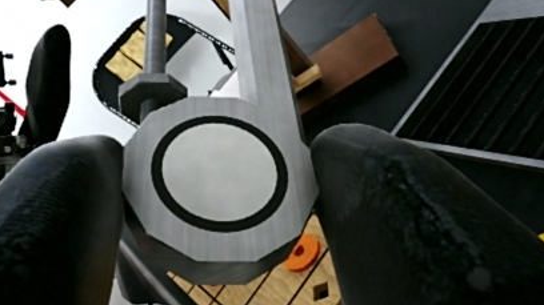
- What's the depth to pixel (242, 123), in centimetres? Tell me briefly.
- It's 8.9 centimeters away.
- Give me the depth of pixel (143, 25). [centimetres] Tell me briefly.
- Roughly 158.5 centimeters.
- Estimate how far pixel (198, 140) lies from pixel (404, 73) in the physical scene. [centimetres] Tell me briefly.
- 32.1 centimeters or so.
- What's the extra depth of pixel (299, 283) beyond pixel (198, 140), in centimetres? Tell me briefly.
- 20.5 centimeters more distance.
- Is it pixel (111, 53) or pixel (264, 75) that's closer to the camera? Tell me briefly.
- Pixel (264, 75) is in front.
